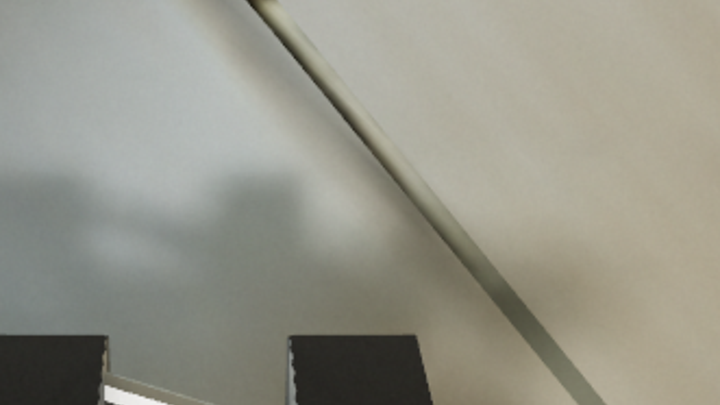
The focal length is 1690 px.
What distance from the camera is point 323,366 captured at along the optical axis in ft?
0.326

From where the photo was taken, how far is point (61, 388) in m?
0.096

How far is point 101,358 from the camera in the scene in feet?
0.326

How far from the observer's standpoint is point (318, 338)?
103 mm

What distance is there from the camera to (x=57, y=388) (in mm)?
96

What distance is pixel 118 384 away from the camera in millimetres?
100

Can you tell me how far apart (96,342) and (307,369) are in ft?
0.042

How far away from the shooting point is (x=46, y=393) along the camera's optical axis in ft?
0.312

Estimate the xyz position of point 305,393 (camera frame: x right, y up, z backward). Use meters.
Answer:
(-0.003, -0.011, -0.097)

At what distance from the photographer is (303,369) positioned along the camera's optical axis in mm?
99

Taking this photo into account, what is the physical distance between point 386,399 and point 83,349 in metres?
0.018

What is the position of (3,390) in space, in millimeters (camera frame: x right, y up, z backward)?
(-20, -11, -95)

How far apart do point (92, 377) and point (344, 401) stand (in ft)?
0.048

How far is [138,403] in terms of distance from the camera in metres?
0.100

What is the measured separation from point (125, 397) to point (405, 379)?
1.7 centimetres

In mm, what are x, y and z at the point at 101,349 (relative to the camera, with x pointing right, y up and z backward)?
(-15, -9, -100)
